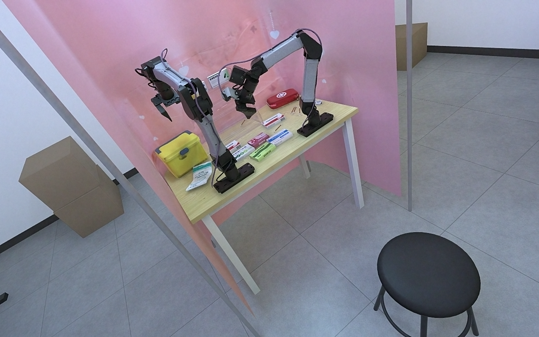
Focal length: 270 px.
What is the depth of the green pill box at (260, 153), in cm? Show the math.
Physical span ≈ 12.7 cm
Edge pixels: (253, 159), (272, 144)
Span in pixels = √((272 - 253)² + (159 - 144)²) = 24 px
Distance from the camera = focal length × physical span / span in pixels = 270 × 12.7 / 24 = 142.9 cm
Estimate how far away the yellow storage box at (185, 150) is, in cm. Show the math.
Physical span ≈ 21.1 cm
Edge pixels: (165, 165), (199, 141)
Span in pixels = √((199 - 165)² + (165 - 141)²) = 42 px
Distance from the camera = focal length × physical span / span in pixels = 270 × 21.1 / 42 = 135.6 cm
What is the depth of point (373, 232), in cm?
166.5
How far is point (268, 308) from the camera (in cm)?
151.0
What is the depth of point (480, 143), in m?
1.942
